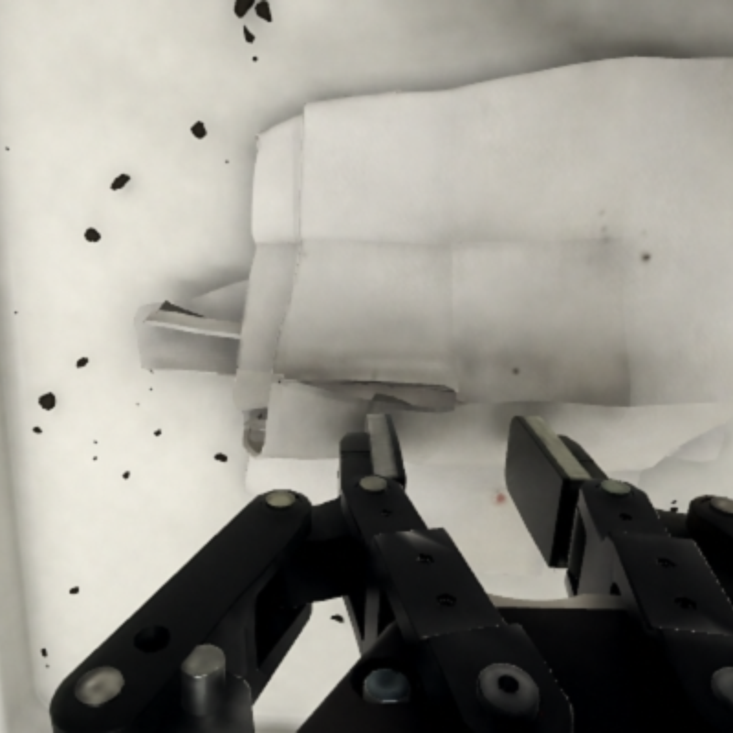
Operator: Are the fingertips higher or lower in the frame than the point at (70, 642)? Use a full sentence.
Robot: The fingertips are higher in the frame.
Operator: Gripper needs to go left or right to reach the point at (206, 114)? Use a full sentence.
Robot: To bring the tool in line with the point at (206, 114), nudge it left.
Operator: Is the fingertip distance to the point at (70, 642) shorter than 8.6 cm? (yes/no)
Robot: No
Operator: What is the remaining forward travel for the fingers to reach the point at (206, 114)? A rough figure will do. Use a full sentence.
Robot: The approach depth from the fingertips to the point at (206, 114) is about 0.06 m.
